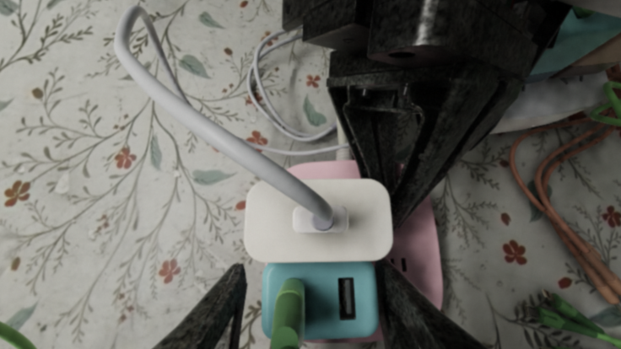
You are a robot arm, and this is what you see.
Distance from camera to the green cable at x=593, y=333 minus distance to the white cable at x=167, y=98: what is it, in mm? Answer in JSON.
Answer: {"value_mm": 95}
Distance from camera to the surface at x=269, y=61 minus distance to the surface at x=432, y=148: what is it, in mm? Answer in JSON.
Answer: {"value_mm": 107}
Distance from camera to the surface at x=208, y=30 minus distance to the orange cable at x=585, y=250: what is it, in mm? Answer in JSON.
Answer: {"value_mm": 52}
Distance from camera to the surface at x=603, y=64 minus distance to the surface at x=467, y=96: what is it, in mm? Answer in JSON.
Answer: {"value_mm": 69}
Give the depth of the surface at x=515, y=260 relative to the camera. (in mm) Answer in JSON.
Answer: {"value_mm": 150}
Please estimate how far the green cable at x=593, y=333 lies from the surface at x=603, y=64. (in mm) Answer in JSON.
Answer: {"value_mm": 167}
